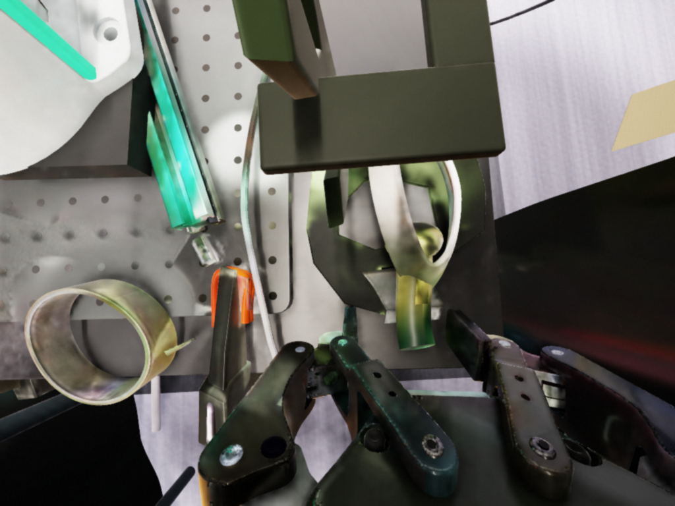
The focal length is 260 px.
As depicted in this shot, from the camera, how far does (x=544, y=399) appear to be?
7.6cm

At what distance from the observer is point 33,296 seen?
7.45 inches

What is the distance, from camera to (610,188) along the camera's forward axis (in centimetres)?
45.1

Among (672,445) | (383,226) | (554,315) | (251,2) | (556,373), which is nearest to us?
(251,2)

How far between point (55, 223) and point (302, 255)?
7.37 inches

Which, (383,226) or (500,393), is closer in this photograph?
(500,393)

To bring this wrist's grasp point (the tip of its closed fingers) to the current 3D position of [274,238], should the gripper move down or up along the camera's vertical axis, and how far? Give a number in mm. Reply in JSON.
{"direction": "up", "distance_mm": 53}

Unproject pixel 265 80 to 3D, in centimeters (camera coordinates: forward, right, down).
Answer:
(19.1, -5.4, -12.8)

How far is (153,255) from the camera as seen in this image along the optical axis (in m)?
0.188

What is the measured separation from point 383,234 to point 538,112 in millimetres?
1333

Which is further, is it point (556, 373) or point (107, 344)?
point (107, 344)

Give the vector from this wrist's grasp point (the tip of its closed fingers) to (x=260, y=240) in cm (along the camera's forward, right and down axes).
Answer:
(2.3, -9.5, -5.2)

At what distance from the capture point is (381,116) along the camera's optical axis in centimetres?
5.7

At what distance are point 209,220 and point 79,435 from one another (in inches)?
41.64

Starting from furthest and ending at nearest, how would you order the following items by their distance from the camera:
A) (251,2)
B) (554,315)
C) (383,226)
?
(554,315) > (383,226) > (251,2)

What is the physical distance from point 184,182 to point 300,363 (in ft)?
0.454

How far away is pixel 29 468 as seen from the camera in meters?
0.641

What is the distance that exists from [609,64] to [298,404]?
1.722 metres

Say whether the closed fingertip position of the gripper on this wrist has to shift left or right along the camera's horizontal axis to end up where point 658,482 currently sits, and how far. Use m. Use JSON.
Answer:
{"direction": "right", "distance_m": 0.042}

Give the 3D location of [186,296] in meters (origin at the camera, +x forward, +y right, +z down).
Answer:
(0.185, -0.108, 0.031)

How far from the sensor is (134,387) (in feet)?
0.547

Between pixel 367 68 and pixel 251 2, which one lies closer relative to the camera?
pixel 251 2

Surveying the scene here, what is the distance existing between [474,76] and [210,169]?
18.6 centimetres

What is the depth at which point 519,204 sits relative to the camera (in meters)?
1.033

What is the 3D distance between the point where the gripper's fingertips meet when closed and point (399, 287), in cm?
2.1

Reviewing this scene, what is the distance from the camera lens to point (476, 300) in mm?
189

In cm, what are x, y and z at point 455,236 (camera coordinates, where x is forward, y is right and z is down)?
(15.5, 7.1, -1.0)
